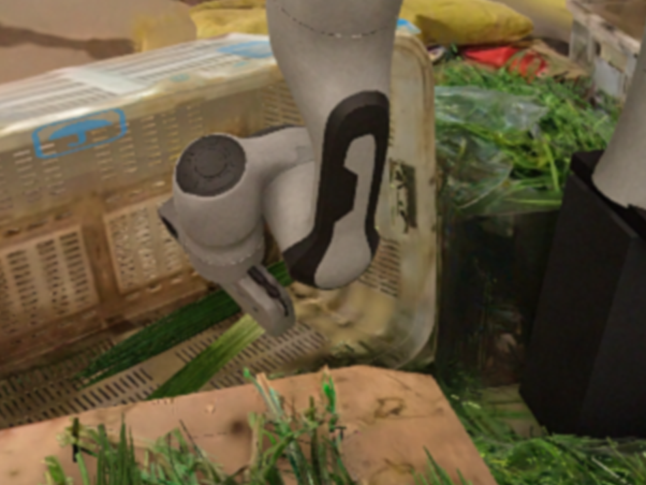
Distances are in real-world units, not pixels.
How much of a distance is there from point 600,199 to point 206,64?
19.35 inches

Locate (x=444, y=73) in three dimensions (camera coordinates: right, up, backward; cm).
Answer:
(21.7, 29.9, -149.8)

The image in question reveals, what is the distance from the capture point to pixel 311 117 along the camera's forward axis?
2.333ft

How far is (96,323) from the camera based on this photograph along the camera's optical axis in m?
1.277

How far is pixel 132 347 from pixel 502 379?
523 millimetres

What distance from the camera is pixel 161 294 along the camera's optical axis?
133.6 cm

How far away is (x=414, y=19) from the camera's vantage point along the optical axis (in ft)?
5.342

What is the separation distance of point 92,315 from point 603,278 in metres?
0.746

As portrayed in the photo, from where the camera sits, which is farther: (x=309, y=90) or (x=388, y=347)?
(x=388, y=347)

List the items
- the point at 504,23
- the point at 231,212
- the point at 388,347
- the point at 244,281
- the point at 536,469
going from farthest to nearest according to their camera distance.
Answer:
the point at 504,23 > the point at 388,347 > the point at 244,281 > the point at 536,469 > the point at 231,212

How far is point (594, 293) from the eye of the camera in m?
0.961

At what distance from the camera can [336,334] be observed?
124.8cm

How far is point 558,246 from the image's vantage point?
40.54 inches

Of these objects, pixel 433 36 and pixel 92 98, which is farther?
pixel 433 36

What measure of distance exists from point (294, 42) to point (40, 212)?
0.629 meters

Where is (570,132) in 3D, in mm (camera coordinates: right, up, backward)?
(363, 162, -1226)

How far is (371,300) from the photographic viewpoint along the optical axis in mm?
1277

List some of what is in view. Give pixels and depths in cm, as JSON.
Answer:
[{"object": "clear plastic bag", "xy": [467, 190], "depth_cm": 105.7}]
